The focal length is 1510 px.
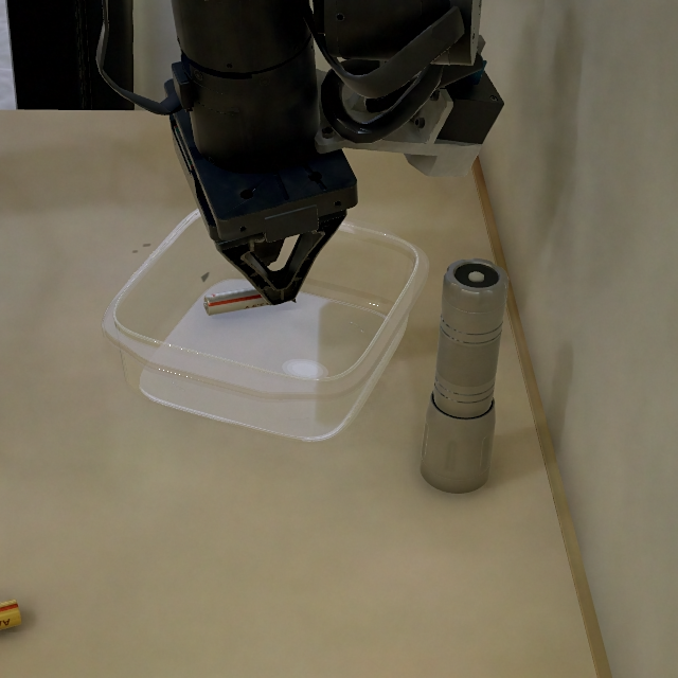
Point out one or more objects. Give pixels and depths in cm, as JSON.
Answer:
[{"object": "grey cylinder", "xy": [480, 290], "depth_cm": 60.5}, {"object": "grey flashlight", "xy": [448, 426], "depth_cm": 64.5}]

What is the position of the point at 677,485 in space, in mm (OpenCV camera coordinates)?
(111, 48, 497)

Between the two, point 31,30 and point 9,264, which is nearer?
point 9,264

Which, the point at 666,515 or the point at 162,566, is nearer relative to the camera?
the point at 666,515

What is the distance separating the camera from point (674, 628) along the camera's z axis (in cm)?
50.1

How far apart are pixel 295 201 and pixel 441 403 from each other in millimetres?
107

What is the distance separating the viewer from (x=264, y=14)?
600 mm

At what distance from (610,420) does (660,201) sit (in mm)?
105

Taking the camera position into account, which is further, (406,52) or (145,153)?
(145,153)

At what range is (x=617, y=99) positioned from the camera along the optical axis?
575mm

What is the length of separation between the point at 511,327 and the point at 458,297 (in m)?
0.164

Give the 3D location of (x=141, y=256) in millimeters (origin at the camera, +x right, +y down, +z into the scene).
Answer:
(-105, -44, 805)

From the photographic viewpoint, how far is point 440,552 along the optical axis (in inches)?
25.04

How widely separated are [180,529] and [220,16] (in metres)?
0.213

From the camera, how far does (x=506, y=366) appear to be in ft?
2.431

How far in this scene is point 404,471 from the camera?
0.676 m

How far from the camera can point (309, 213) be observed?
65.6 centimetres

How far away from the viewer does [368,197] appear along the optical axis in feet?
2.830
